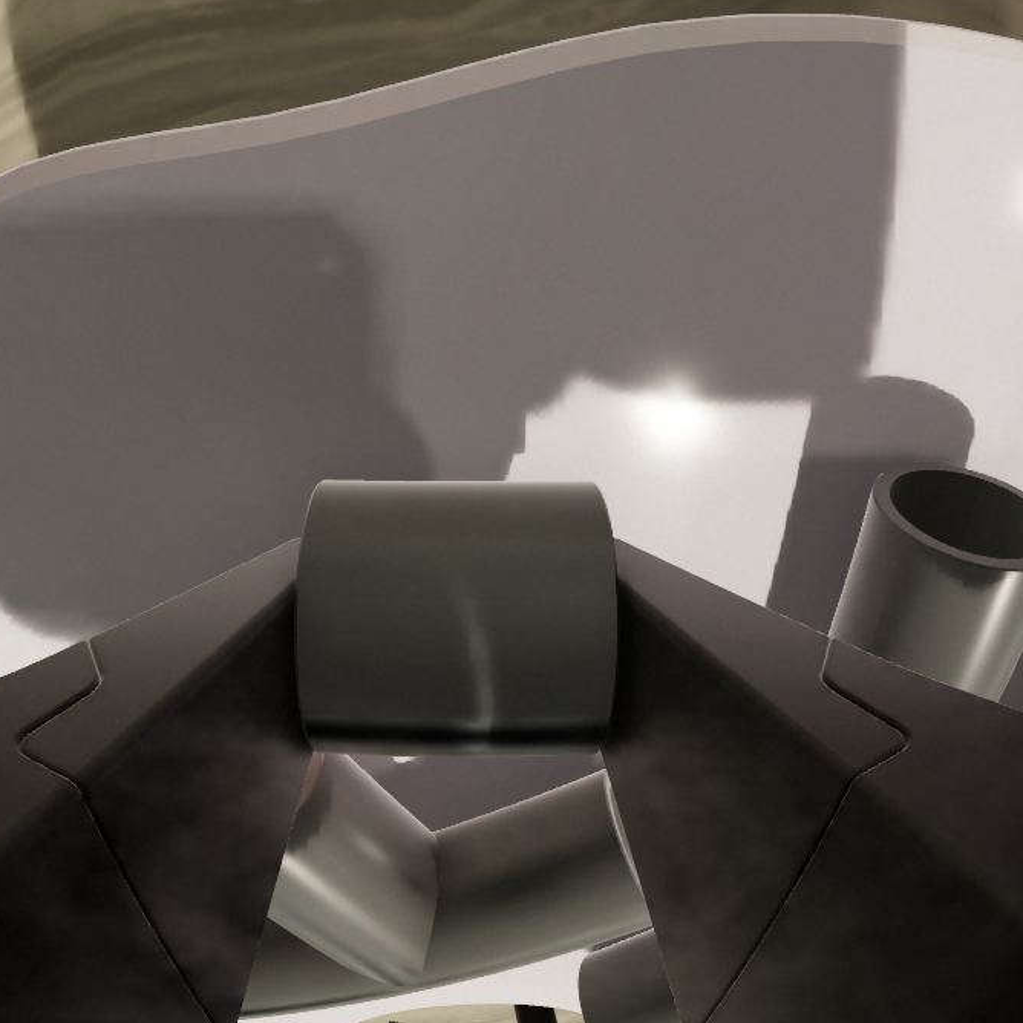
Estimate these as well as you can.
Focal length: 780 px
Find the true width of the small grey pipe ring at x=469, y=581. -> 3 cm.
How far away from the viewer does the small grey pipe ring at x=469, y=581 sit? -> 7 cm.
